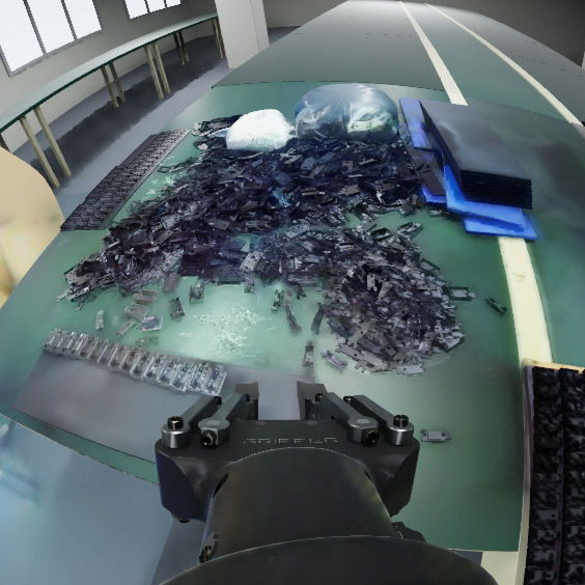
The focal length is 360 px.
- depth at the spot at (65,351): 16.5 in
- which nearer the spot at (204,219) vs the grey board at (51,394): The grey board at (51,394)
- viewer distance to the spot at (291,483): 2.7 in
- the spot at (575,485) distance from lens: 9.6 in
